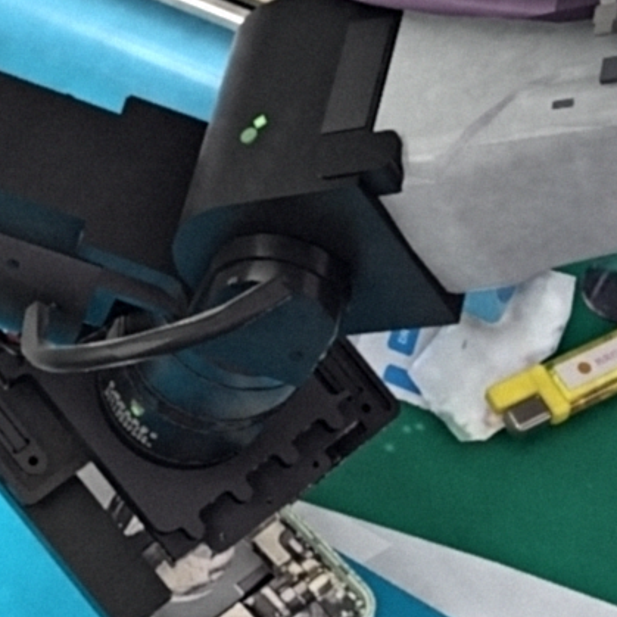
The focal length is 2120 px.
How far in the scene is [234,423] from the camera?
61.9cm

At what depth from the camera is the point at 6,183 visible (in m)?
0.550

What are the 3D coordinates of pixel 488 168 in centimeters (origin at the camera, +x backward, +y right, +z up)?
(-48.3, 4.0, 3.1)

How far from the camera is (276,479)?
0.681m

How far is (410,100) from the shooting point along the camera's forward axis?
0.496 m

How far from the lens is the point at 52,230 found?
559 millimetres

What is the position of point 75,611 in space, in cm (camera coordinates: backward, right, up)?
(-78.8, -8.7, -11.4)

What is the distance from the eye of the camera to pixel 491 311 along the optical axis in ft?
2.787

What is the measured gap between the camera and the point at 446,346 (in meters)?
0.855

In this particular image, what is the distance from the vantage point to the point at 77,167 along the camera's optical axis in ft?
1.832

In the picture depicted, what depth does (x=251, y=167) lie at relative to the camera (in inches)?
20.04
